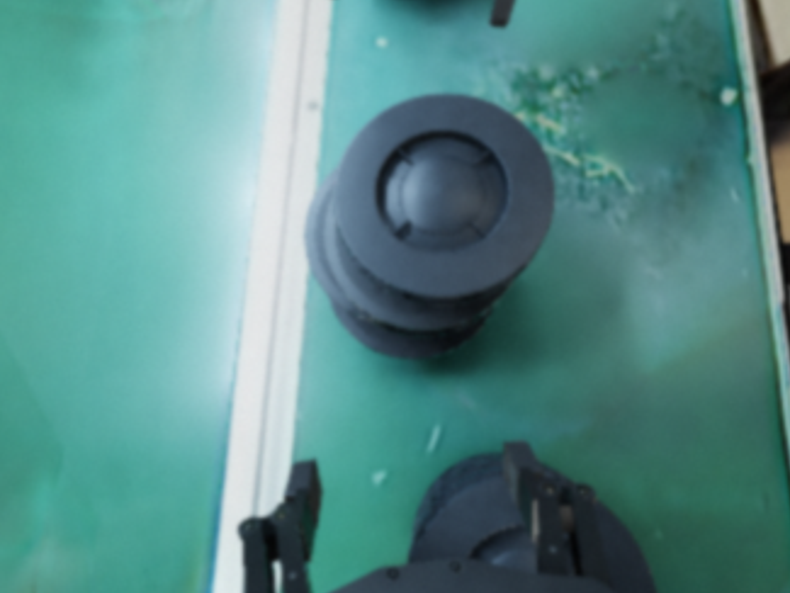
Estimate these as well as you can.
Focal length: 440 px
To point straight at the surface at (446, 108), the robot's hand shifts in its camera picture up.
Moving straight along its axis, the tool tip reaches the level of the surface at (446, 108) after 4.4 in.
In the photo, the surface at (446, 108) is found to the right of the gripper.
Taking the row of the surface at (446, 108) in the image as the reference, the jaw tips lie below it.
